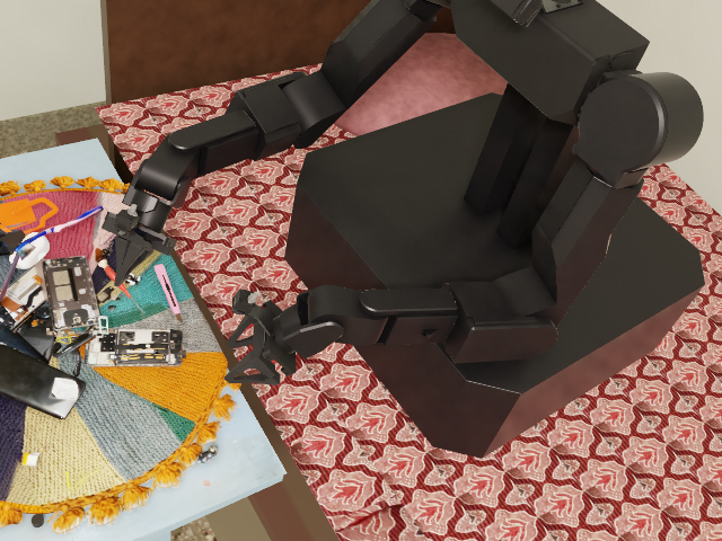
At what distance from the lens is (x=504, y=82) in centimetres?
205.5

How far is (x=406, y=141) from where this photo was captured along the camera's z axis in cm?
160.6

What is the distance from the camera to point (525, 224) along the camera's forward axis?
4.639ft

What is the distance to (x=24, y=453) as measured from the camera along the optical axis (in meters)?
1.158

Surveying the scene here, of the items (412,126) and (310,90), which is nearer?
(310,90)

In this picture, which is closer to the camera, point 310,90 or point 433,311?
point 433,311

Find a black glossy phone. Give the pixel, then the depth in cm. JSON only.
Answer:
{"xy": [24, 381], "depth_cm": 121.9}

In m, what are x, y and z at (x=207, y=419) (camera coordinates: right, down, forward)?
(-0.236, 0.229, 1.251)

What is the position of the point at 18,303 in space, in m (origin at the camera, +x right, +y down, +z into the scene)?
(-0.551, 0.054, 1.313)

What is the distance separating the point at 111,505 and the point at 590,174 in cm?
79.1

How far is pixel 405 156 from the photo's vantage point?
1.577 m

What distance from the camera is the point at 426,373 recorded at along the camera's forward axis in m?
1.339

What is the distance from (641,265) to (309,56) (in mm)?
1071

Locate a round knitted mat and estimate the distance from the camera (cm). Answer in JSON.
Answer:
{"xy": [165, 426], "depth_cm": 122.6}

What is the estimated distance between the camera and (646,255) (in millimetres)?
1516

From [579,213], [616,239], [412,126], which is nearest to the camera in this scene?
[579,213]

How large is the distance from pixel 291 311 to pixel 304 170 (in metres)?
0.419

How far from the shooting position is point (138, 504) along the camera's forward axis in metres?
1.140

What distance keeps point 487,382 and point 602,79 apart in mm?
484
